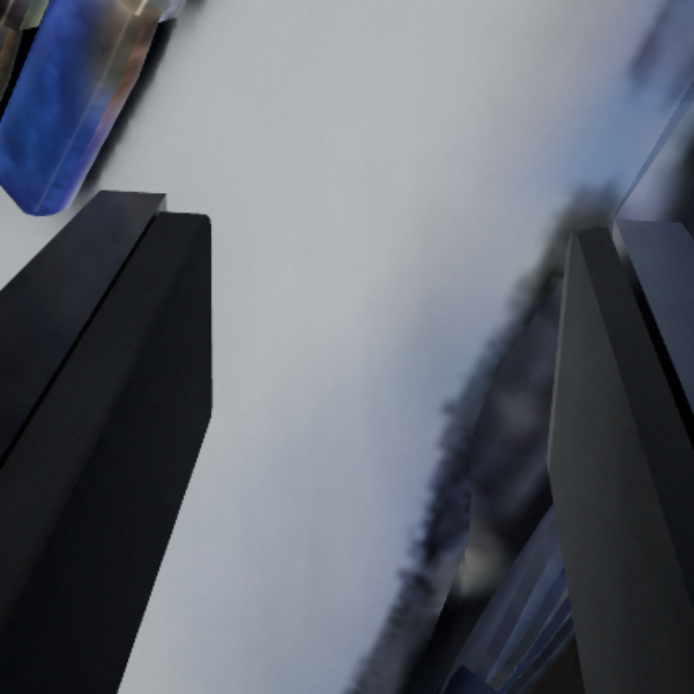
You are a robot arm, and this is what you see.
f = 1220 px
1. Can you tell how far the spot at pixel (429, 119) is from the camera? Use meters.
Close to 0.108 m.
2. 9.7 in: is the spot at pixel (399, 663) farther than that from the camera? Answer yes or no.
No
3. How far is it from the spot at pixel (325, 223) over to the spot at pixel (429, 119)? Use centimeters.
That's roughly 1.8 cm.
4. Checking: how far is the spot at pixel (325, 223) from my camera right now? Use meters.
Roughly 0.121 m.
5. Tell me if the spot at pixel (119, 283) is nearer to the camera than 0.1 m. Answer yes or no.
Yes
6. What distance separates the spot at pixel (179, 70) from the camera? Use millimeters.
124 mm or so.
